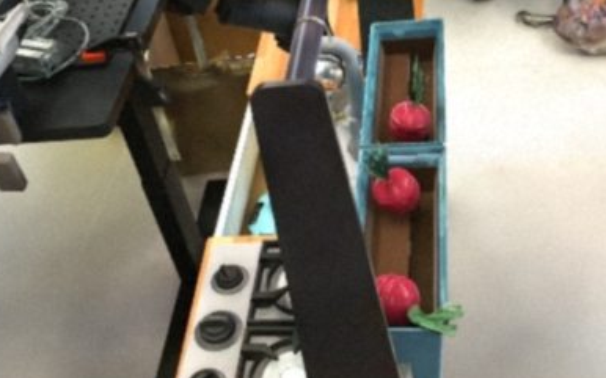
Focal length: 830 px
From the viewpoint of this shot, is the red radish plant near (405, 297) under 1.1 feet away? Answer: No.
Estimate the camera's range to the rucksack near (589, 14). Answer in feet. Tell me briefly. Answer: Somewhere near 7.2 feet.
please estimate depth for the spot at pixel (587, 38)
Answer in feet. Tell me briefly. Answer: Around 7.2 feet.
What is the depth value of the stove knob near (215, 327)? Answer in feet. Tell me briefly. Answer: About 3.3 feet.
Farther one, the spot at pixel (250, 356) or the spot at pixel (38, 88)? Tell me briefly. Answer: The spot at pixel (38, 88) is further away.
Compute the depth of the spot at pixel (344, 88) in camera coordinates. Answer in feet. Tell me briefly. Answer: It's roughly 4.3 feet from the lens.
